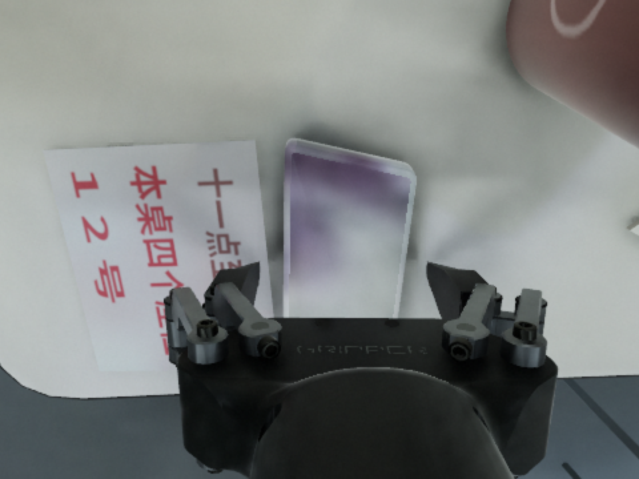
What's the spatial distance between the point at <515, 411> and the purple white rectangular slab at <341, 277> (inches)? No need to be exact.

5 inches

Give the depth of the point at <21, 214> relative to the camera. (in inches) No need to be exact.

9 inches

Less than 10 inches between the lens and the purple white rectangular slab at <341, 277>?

yes

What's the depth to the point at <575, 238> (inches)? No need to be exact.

9 inches

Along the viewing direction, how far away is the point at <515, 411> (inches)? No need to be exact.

4 inches

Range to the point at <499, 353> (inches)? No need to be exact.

5 inches

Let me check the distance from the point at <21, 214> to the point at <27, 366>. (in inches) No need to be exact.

4 inches

